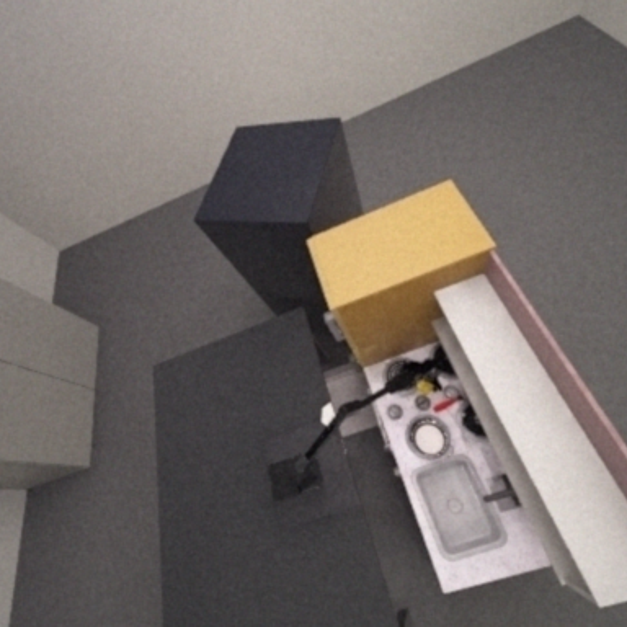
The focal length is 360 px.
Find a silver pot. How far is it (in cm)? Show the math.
Position in the image: (431, 435)
Opposite edges: (433, 421), (433, 455)
Span in the image = 455 - 421 = 34 px
Physical span ≈ 10.0 cm
Depth = focal length * physical span / span in the image = 360 * 10.0 / 34 = 105.9 cm
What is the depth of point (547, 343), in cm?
71.8
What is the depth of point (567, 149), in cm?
200.9
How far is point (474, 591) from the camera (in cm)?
131.9
